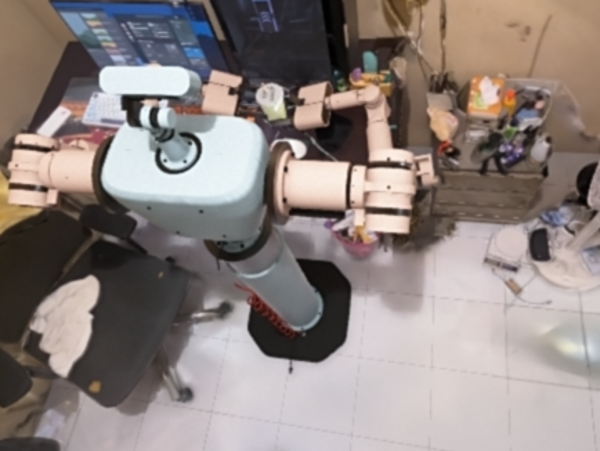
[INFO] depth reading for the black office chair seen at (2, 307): 1.5 m.
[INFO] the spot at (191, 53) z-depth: 1.5 m.
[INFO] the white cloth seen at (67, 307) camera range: 1.7 m.
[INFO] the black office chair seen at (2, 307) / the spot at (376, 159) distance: 1.4 m.
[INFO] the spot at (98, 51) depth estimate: 1.6 m.
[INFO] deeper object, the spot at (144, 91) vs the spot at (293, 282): The spot at (293, 282).
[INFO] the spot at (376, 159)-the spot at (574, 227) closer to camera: The spot at (376, 159).
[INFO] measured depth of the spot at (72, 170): 0.9 m.
